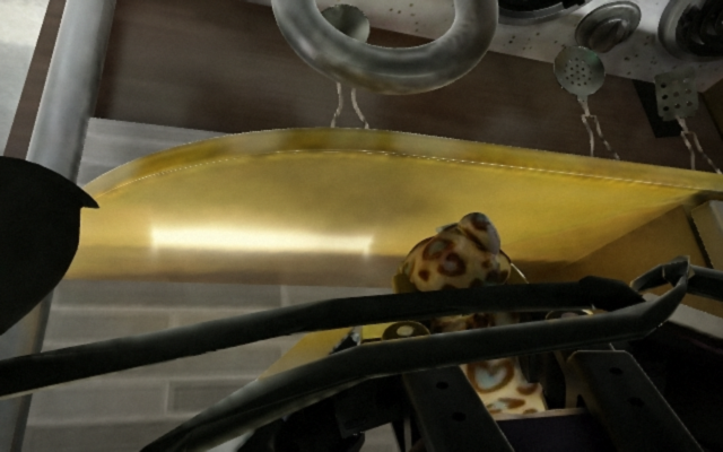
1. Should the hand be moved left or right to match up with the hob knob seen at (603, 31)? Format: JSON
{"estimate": "right"}
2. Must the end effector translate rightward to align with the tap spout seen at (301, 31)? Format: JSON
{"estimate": false}
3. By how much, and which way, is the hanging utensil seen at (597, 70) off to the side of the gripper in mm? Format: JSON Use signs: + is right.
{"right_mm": 157}
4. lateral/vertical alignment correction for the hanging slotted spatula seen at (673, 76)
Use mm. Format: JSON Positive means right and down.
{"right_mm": 232, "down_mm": -73}
